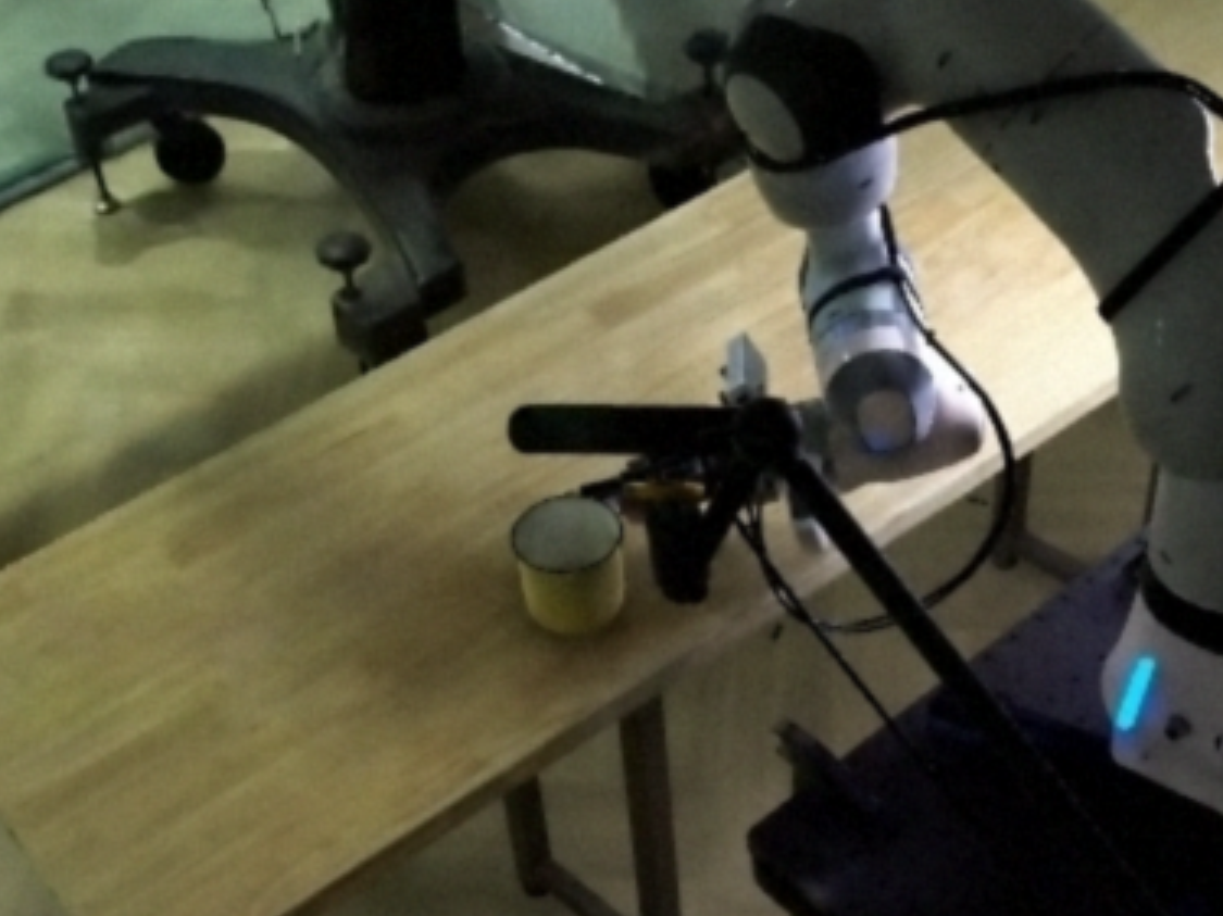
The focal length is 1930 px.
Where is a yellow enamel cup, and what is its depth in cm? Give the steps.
Position in the image: (575, 555)
Opposite edges: (567, 489), (567, 632)
Size in the image = 632 - 489 = 143 px
True size: about 12.4 cm
Depth = focal length * true size / size in the image = 1930 * 12.4 / 143 = 167.4 cm
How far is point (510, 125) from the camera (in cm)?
309.2
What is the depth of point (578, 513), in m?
1.684
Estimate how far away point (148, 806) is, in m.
1.590
